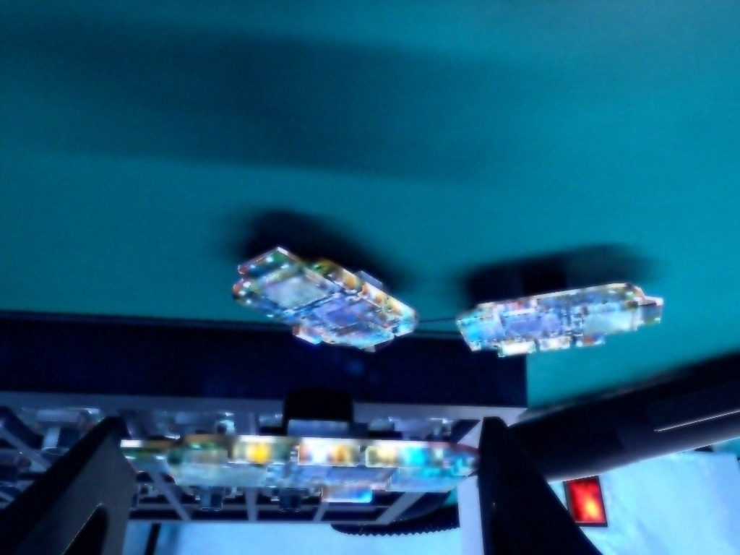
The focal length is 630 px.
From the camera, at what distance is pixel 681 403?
11.27 inches

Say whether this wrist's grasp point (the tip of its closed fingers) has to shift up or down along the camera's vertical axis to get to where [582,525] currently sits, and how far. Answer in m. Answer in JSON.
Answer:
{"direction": "down", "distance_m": 0.117}

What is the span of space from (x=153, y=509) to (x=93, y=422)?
0.261 metres

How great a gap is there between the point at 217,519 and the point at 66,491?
0.450m

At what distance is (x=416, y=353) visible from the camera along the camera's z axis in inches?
10.08

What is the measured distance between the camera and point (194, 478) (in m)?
0.120

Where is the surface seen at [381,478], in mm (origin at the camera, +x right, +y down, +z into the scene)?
(3, 43, 135)

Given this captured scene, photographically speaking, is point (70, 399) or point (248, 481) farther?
point (70, 399)

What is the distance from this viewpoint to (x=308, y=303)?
0.200 m

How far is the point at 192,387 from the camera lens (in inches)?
9.36

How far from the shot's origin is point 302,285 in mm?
184

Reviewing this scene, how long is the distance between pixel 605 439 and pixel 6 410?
274mm

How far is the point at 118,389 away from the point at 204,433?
5.2 centimetres

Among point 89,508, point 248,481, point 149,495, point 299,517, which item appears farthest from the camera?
point 299,517

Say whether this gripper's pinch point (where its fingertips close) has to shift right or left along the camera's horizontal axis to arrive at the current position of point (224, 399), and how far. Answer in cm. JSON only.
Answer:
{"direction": "left", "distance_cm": 4.3}

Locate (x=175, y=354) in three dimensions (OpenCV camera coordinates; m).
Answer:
(-0.074, 0.029, 0.242)

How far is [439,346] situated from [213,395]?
0.091 metres

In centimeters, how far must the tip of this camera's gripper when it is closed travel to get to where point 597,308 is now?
12.2

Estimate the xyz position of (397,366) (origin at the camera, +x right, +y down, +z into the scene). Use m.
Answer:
(0.011, 0.035, 0.253)

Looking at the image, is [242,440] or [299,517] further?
[299,517]

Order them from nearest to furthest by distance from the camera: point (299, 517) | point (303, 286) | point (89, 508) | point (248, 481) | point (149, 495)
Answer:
point (89, 508), point (248, 481), point (303, 286), point (149, 495), point (299, 517)

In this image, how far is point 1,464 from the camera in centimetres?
32.4

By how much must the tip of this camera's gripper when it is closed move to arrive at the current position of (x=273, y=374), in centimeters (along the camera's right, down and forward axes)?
(-2.5, 0.7, 12.4)

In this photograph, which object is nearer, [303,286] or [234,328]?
[303,286]

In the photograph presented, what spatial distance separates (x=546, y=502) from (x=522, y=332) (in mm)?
135

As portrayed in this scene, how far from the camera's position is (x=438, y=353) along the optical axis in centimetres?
25.7

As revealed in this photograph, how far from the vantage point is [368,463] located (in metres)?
0.110
